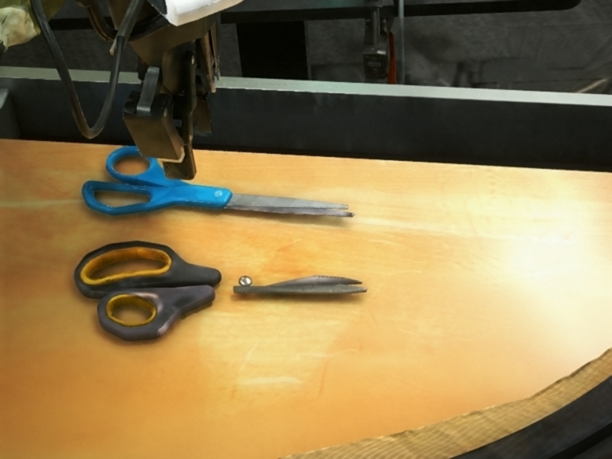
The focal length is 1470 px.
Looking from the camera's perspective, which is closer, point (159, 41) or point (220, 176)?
point (159, 41)

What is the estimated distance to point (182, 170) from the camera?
1007 mm

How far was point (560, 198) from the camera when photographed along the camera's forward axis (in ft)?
3.406

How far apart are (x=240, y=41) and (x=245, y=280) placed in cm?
60.0

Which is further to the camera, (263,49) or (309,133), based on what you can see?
(263,49)

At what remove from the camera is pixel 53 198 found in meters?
1.070

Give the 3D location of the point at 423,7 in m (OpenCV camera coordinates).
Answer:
(0.114, -0.214, 1.417)

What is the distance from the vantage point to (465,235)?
1018mm

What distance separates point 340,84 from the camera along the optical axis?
1.357m

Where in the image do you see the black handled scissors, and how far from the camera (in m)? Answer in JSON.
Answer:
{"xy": [178, 277], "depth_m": 0.992}

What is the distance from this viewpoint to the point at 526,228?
1019mm

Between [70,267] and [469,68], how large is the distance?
1.607 m

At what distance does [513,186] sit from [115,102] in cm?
48.7

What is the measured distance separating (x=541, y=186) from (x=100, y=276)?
318mm

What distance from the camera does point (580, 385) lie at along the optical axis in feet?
2.782

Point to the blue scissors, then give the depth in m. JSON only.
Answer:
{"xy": [197, 198], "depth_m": 1.048}

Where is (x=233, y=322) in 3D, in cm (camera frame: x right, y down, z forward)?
(-4.8, 6.2, 97.4)

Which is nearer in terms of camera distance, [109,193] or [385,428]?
[385,428]

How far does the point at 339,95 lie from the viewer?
1.349 meters
